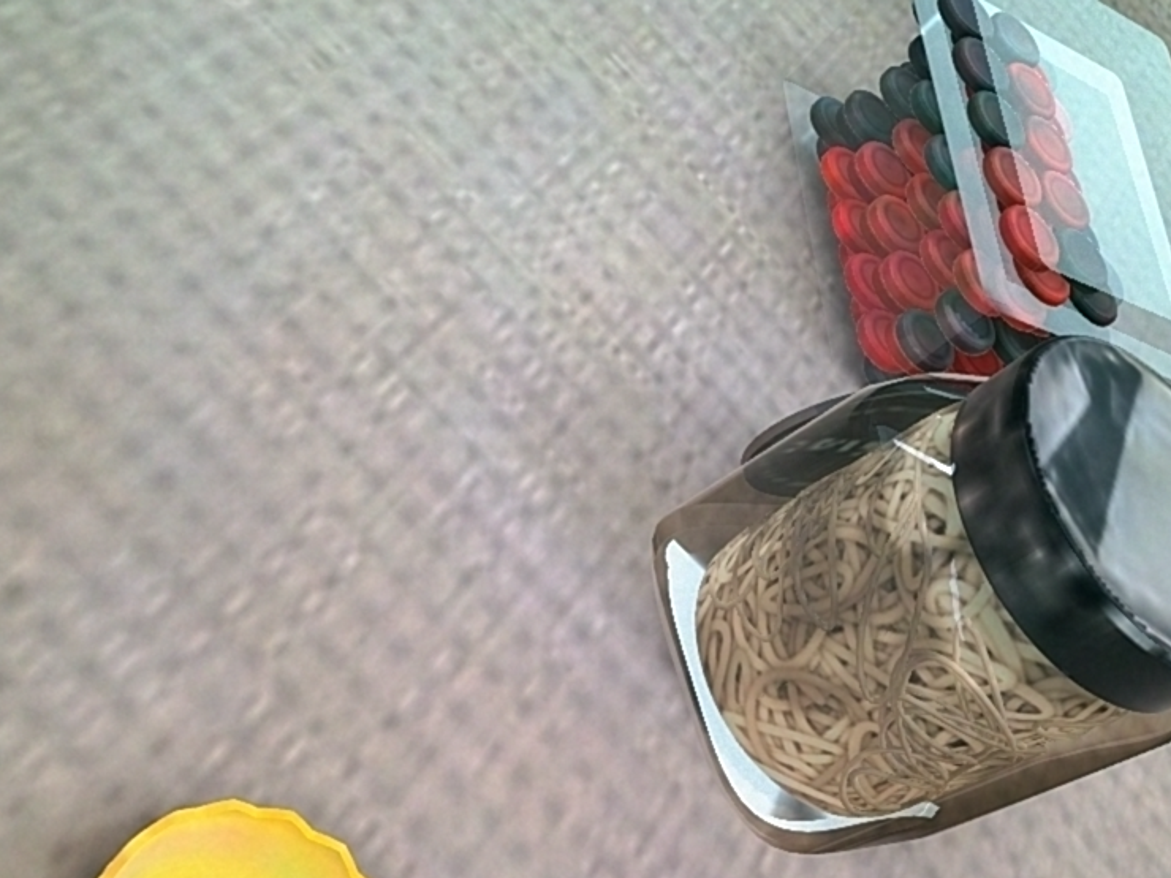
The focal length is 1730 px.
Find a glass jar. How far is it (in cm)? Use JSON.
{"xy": [803, 562], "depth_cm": 31.1}
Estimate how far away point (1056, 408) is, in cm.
29.5
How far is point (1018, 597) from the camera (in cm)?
28.7
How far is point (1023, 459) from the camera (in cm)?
28.5
